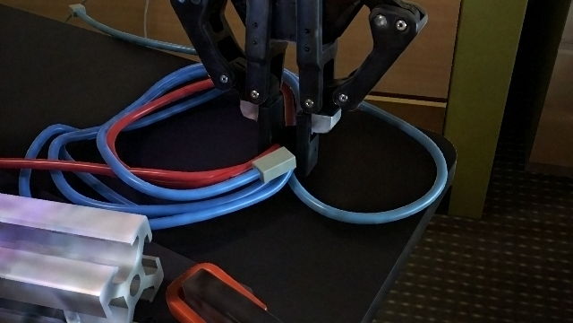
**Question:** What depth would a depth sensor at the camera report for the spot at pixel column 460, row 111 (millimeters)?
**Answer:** around 1111 millimetres

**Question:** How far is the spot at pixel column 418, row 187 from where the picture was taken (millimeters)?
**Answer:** around 350 millimetres

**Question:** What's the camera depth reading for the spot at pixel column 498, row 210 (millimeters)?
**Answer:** around 1288 millimetres

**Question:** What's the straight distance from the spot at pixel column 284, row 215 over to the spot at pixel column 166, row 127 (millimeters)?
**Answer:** around 112 millimetres

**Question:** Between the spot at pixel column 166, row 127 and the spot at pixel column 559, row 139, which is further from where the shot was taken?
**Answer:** the spot at pixel column 559, row 139

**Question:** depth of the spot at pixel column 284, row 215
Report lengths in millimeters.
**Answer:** around 339 millimetres

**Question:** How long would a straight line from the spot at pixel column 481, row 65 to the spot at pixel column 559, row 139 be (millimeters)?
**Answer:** around 344 millimetres

